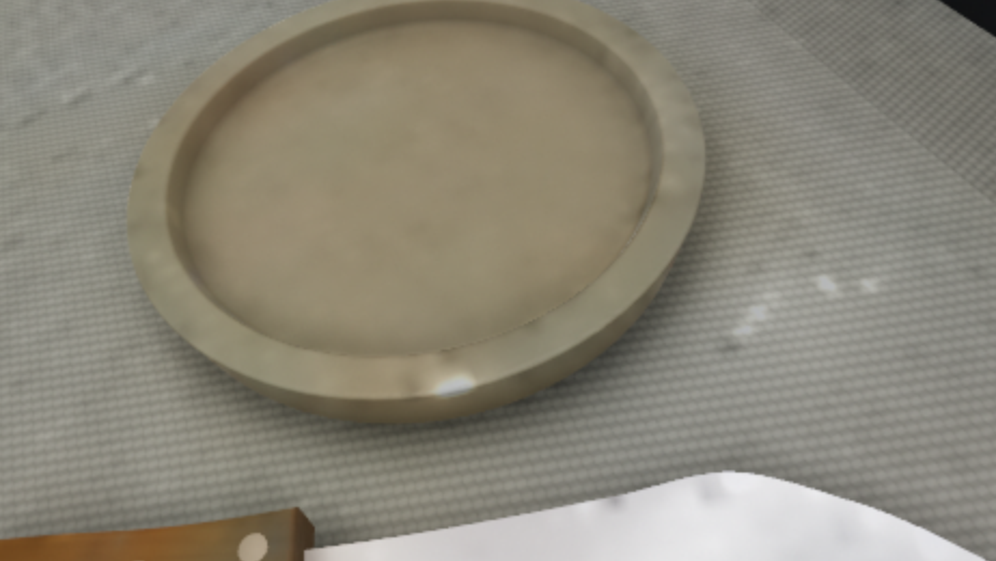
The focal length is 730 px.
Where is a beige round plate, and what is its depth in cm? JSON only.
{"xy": [490, 128], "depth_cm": 17.5}
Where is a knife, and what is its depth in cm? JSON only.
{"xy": [658, 559], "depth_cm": 11.7}
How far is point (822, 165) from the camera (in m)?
0.171
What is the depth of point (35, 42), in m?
0.237
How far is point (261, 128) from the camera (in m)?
0.184
